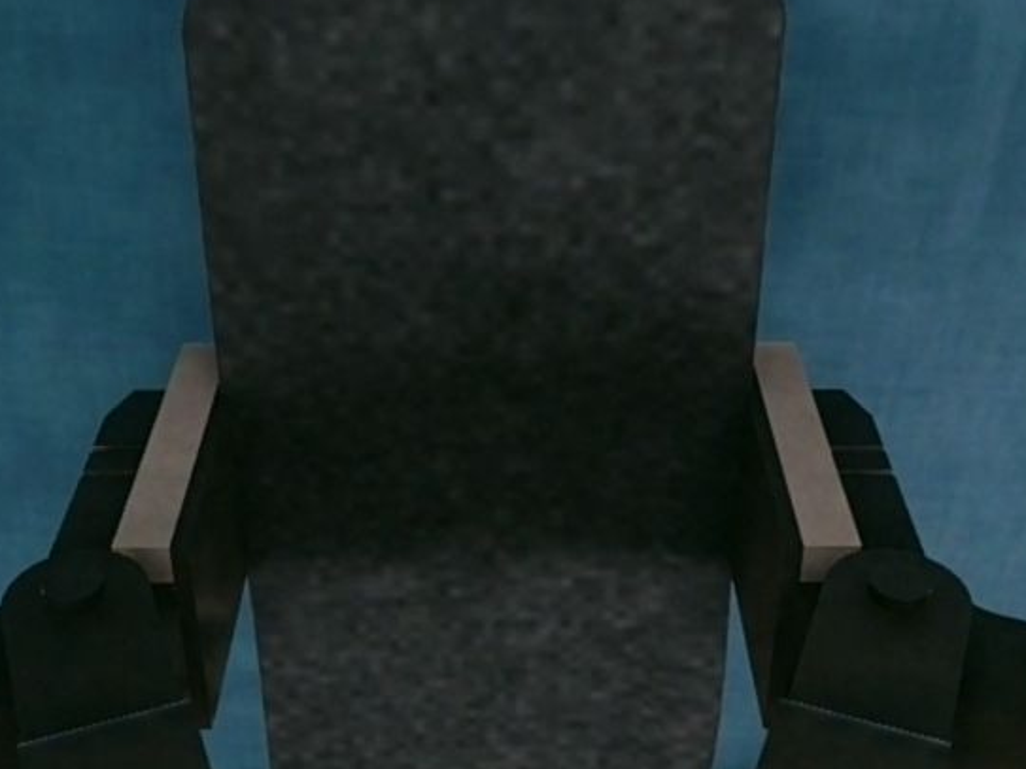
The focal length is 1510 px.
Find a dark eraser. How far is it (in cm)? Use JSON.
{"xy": [531, 348], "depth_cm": 14.9}
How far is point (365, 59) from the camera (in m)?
0.134
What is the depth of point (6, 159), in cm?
19.6
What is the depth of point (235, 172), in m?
0.139
